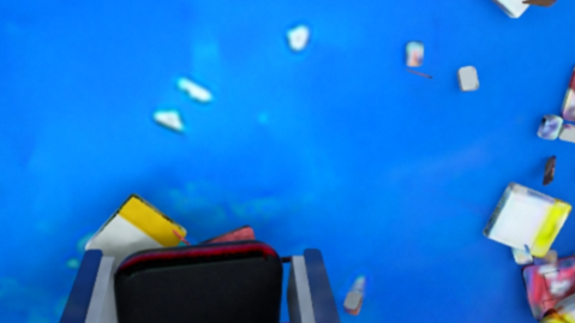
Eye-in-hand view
The separation between the fingertips and the battery at x=538, y=226 measures 4 inches.
